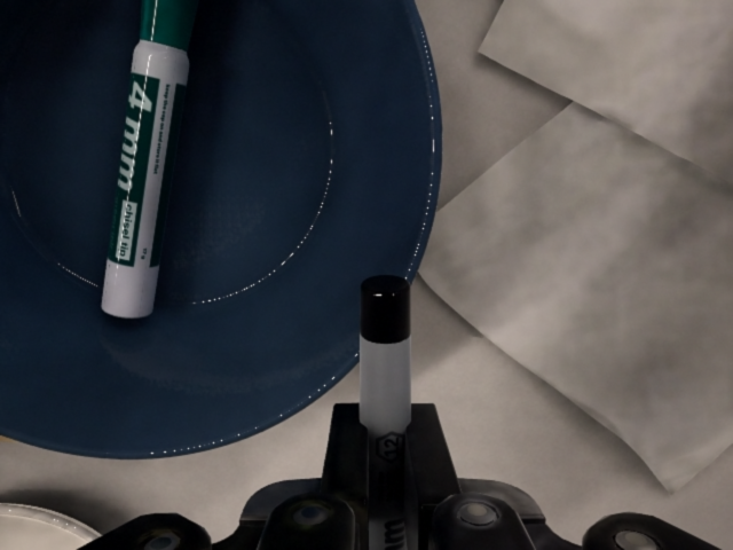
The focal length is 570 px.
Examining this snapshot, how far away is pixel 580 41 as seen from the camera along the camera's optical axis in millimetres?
204

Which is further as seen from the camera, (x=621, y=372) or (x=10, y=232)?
(x=621, y=372)

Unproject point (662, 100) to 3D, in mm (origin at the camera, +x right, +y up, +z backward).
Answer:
(110, 65, -210)

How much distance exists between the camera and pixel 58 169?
0.672ft

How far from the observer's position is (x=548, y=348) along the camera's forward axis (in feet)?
0.767

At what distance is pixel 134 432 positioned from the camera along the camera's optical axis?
17.4 cm

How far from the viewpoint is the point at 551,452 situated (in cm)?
25.1

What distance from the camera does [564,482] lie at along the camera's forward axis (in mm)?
255

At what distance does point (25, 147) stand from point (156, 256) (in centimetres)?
6.1

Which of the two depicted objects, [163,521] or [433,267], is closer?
[163,521]

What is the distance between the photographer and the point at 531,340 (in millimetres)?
233

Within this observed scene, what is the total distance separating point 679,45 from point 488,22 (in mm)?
70

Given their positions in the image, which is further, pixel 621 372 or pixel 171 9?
pixel 621 372

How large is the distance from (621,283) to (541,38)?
0.100m

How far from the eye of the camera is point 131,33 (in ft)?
0.637

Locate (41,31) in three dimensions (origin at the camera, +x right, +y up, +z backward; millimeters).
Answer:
(-110, 83, -193)

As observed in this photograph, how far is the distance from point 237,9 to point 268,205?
0.221 feet
